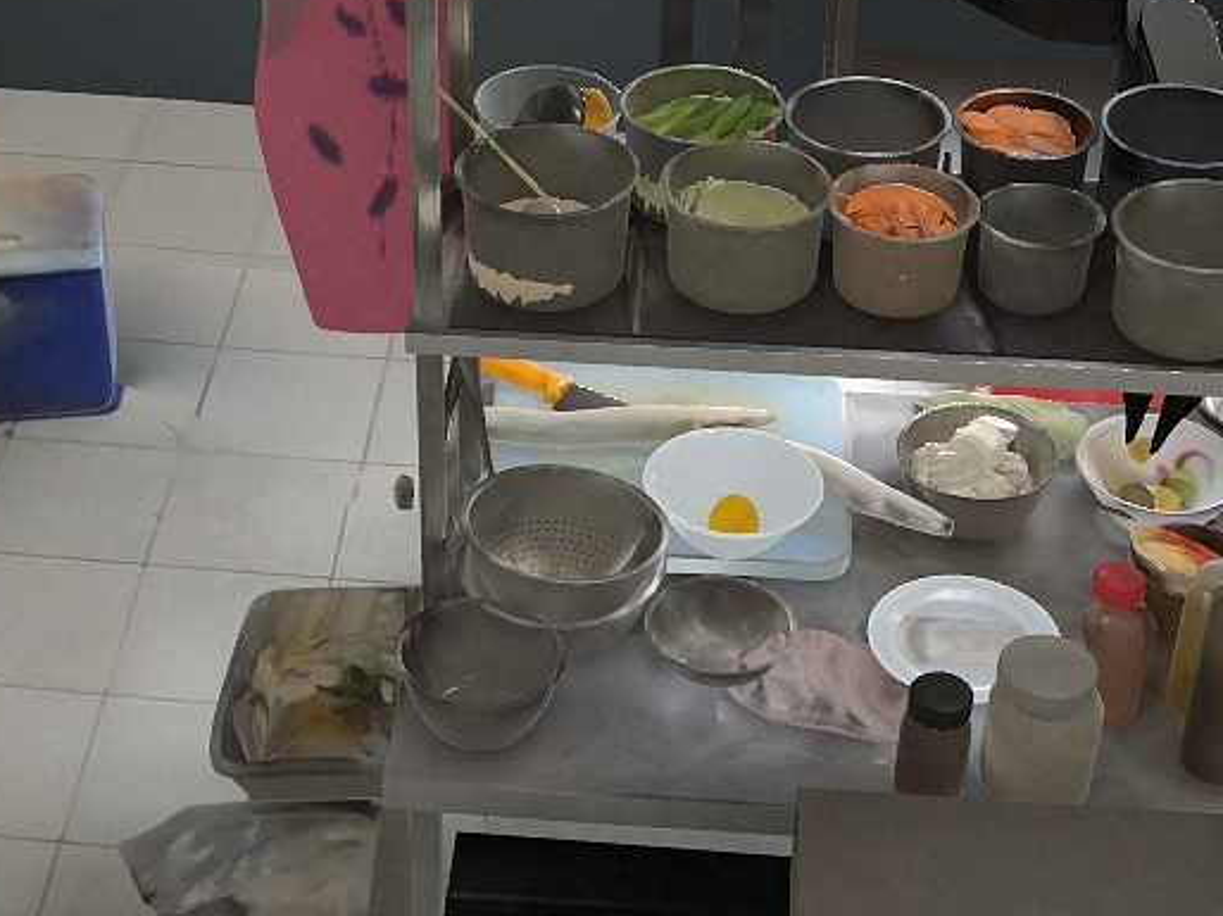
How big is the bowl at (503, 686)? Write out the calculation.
True size ≈ 16.2 cm
Opposite edges: (414, 702), (556, 631)
Apparent size = √((556 - 414)² + (702 - 631)²) = 159 px
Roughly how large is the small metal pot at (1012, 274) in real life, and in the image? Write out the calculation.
True size ≈ 10.0 cm
Opposite edges: (980, 248), (1092, 248)
Apparent size = 1092 - 980 = 112 px
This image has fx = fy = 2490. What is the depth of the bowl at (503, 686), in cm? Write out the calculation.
Distance = focal length · true size / apparent size = 2490 · 16.2 / 159 = 253.7 cm
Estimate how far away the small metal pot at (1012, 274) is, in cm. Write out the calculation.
Distance = focal length · true size / apparent size = 2490 · 10.0 / 112 = 222.3 cm
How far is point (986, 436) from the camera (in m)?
2.692
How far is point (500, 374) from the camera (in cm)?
289.6
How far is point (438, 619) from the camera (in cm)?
250.4
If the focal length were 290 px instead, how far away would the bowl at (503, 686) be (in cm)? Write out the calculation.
Distance = focal length · true size / apparent size = 290 · 16.2 / 159 = 29.5 cm
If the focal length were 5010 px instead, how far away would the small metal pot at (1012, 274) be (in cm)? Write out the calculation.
Distance = focal length · true size / apparent size = 5010 · 10.0 / 112 = 447.3 cm
